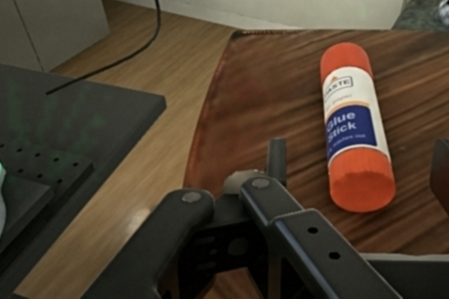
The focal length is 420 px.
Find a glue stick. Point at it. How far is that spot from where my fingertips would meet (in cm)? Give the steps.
Where the fingertips would meet: at (356, 155), depth ~ 16.8 cm
Glue stick: at (357, 148), depth ~ 17.1 cm
Forward = object depth - fingertip depth = 17.1 - 16.8 = 0.3 cm
Right of the fingertips ~ 0.1 cm
Down from the fingertips ~ -0.3 cm
Total distance = sqrt(forward**2 + right**2 + down**2) = sqrt(0.3**2 + 0.1**2 + (-0.3)**2) = 0.4 cm
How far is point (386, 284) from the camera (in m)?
0.075
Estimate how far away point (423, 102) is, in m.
0.238
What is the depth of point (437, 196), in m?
0.158
